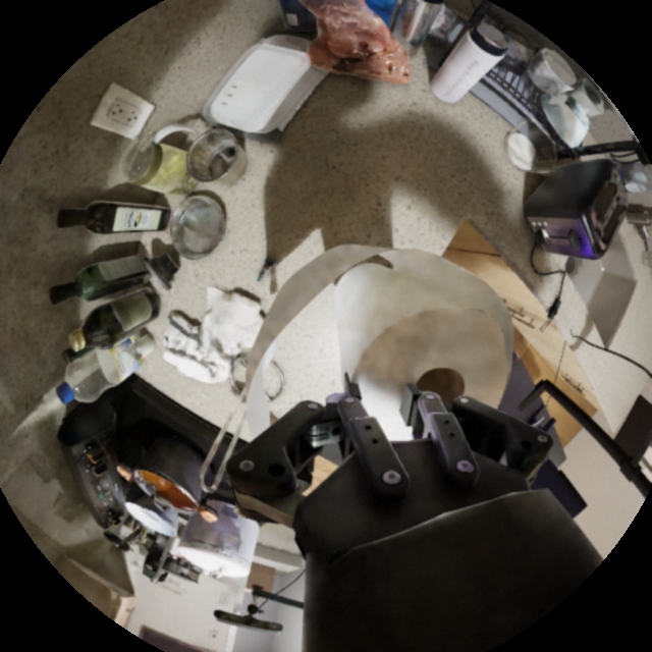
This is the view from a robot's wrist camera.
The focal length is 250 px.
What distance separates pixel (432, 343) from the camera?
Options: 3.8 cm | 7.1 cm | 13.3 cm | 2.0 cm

13.3 cm

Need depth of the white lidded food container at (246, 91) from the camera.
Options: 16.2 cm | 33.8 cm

33.8 cm

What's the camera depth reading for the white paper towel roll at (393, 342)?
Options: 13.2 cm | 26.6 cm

13.2 cm

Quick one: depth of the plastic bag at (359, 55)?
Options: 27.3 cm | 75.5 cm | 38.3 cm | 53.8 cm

27.3 cm

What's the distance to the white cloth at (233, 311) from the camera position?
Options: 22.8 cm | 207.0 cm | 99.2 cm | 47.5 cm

47.5 cm

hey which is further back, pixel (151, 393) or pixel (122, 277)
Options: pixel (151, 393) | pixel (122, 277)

pixel (151, 393)

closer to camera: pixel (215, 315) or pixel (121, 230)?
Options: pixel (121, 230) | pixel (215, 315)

pixel (121, 230)

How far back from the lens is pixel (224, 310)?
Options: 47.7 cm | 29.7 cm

47.7 cm

